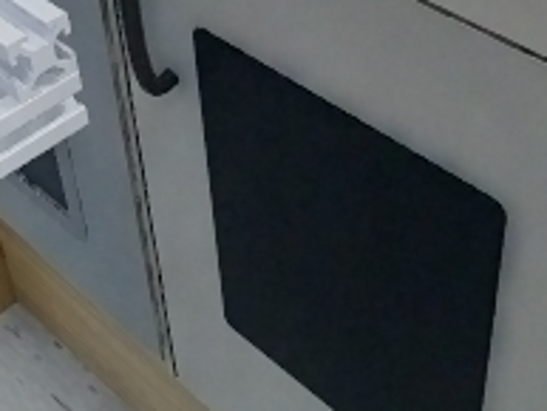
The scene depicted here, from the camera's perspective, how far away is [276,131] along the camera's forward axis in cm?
49.4

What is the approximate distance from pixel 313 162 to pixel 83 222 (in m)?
0.261

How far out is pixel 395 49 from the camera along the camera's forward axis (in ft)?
1.354

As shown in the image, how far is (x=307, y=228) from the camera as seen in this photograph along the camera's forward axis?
0.518 meters

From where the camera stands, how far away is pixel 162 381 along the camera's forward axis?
0.924 meters

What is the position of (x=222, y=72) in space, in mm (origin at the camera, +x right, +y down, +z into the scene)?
(-22, -57, 499)

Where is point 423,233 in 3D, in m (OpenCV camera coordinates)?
(0.056, 0.010, 0.457)

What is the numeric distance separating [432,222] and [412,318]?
6.2 centimetres

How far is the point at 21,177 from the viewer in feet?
2.477

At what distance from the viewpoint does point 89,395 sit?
3.395 feet

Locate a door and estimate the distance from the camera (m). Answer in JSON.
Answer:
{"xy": [301, 228], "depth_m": 0.522}

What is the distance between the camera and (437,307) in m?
0.478

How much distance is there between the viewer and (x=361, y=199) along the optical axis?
475mm
